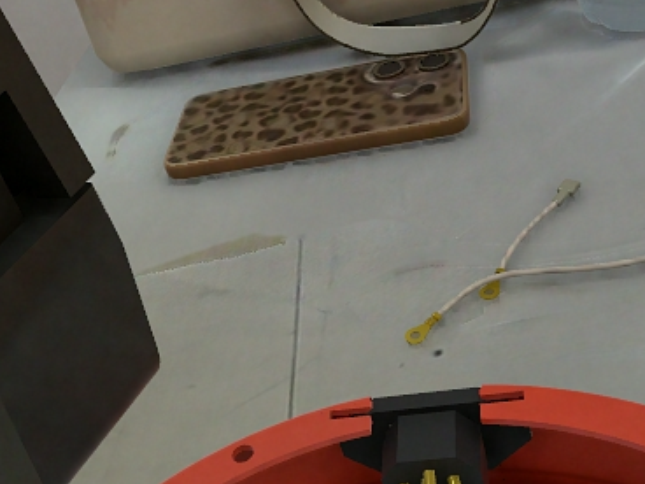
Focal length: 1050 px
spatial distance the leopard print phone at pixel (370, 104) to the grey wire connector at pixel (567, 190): 4.8 inches
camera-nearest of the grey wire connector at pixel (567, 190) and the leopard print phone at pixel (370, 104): the grey wire connector
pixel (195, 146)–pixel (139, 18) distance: 4.6 inches
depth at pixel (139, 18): 23.4 inches
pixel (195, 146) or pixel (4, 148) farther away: pixel (195, 146)
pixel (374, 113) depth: 19.8 inches
